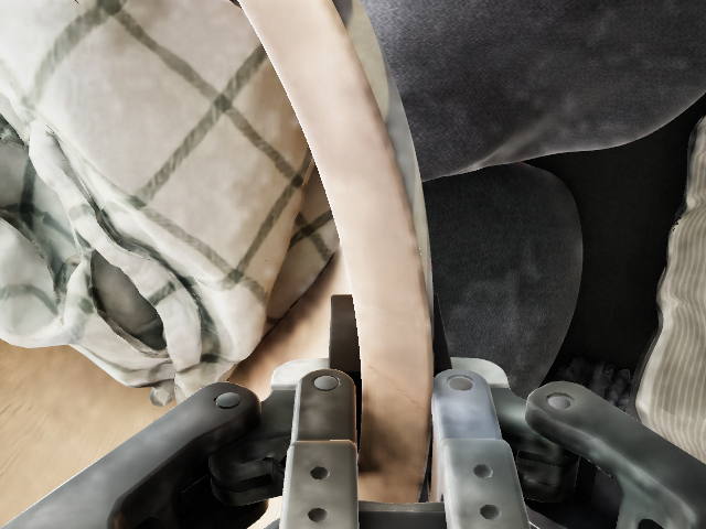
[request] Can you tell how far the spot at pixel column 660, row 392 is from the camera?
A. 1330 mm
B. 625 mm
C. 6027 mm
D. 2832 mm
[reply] B
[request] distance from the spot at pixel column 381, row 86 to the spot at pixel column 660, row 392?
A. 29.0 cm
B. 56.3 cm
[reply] B
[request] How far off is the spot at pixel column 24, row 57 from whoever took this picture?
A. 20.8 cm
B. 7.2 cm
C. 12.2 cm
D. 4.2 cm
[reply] A
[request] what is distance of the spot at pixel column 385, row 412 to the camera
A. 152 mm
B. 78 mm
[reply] A
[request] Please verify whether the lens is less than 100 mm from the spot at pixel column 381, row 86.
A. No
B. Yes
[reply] A
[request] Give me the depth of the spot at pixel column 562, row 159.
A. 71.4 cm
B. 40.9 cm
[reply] A
